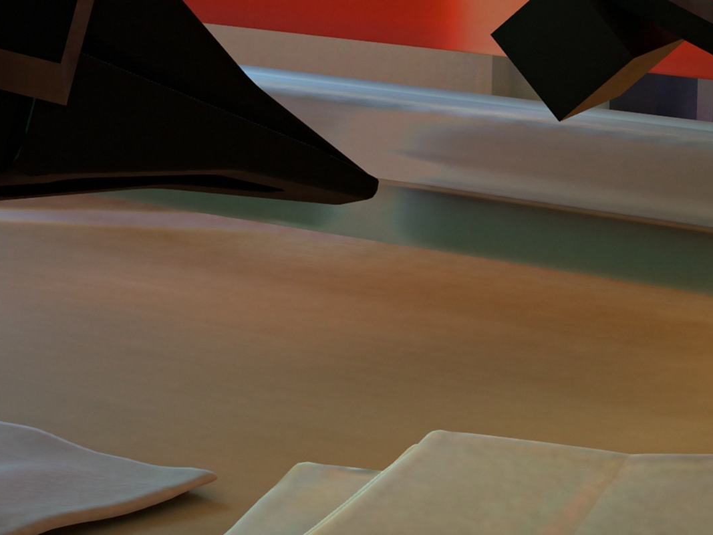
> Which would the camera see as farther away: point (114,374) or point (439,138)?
The more distant is point (439,138).
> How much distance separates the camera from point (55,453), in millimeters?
Approximately 1004 mm.
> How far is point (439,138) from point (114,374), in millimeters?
About 316 mm apart.
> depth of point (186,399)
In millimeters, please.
About 1096 mm from the camera.
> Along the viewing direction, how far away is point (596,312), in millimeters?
I'd say 1249 mm.
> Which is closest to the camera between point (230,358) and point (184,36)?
Point (184,36).
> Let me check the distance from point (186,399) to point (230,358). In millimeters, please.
That's roughly 67 mm.
